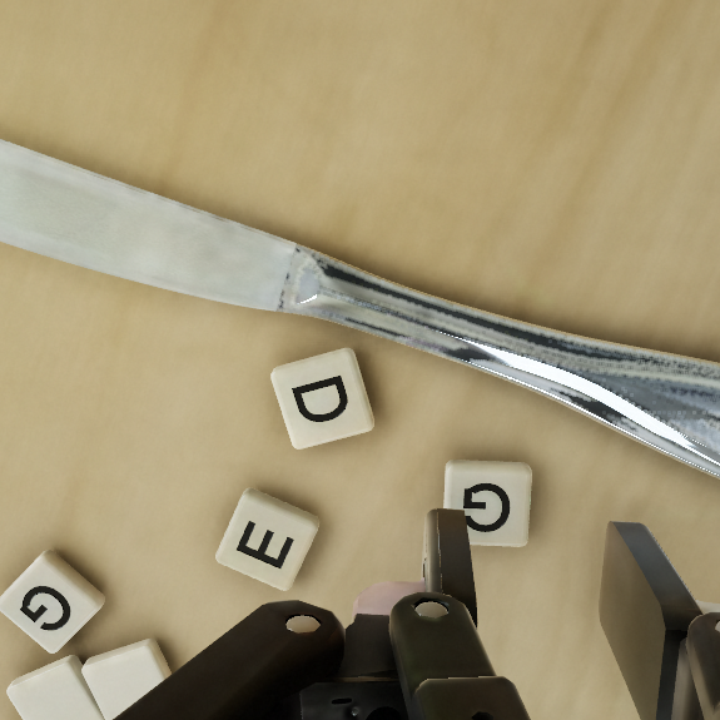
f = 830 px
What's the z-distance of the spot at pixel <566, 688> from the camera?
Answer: 7.8 inches
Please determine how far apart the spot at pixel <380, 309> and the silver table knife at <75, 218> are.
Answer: 2.7 inches
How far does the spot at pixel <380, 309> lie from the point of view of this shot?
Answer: 6.8 inches
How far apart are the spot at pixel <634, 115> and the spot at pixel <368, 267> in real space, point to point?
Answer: 2.5 inches
